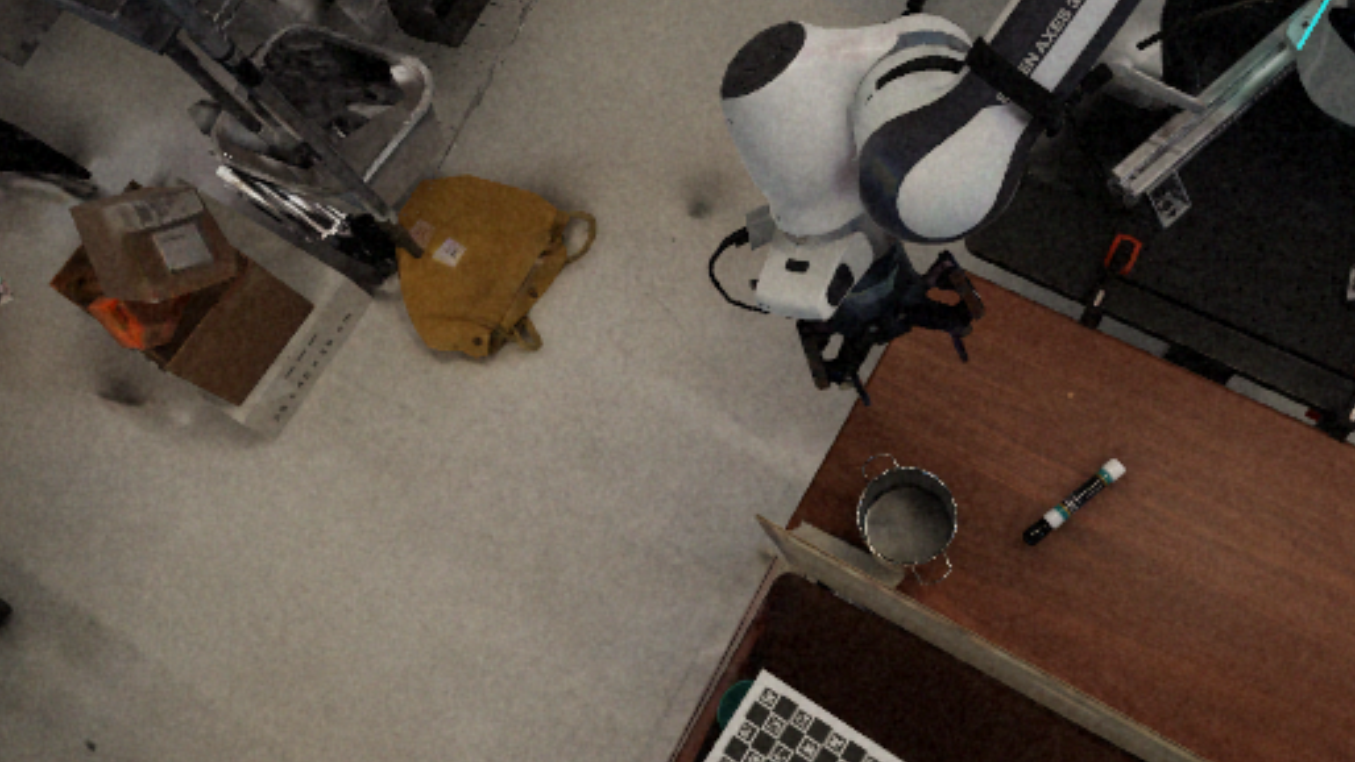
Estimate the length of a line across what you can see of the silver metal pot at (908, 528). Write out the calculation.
True size ≈ 10.5 cm
Opposite edges: (899, 571), (913, 467)
Size in the image = sqrt((913 - 899)^2 + (571 - 467)^2) = 105 px
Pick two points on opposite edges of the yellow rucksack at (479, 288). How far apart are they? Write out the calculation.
True size ≈ 33.8 cm
Opposite edges: (463, 350), (508, 184)
Size in the image = sqrt((508 - 463)^2 + (350 - 184)^2) = 172 px
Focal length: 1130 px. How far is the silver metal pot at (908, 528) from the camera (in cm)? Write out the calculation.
Distance = focal length * true size / size in the image = 1130 * 10.5 / 105 = 113.0 cm
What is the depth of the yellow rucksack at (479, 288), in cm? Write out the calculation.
Distance = focal length * true size / size in the image = 1130 * 33.8 / 172 = 222.1 cm
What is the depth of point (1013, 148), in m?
0.693
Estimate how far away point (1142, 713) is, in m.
1.065
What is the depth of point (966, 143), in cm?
68.3
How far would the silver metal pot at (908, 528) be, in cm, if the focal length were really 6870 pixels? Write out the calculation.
Distance = focal length * true size / size in the image = 6870 * 10.5 / 105 = 687.0 cm
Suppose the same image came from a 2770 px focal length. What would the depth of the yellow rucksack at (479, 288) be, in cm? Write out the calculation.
Distance = focal length * true size / size in the image = 2770 * 33.8 / 172 = 544.3 cm
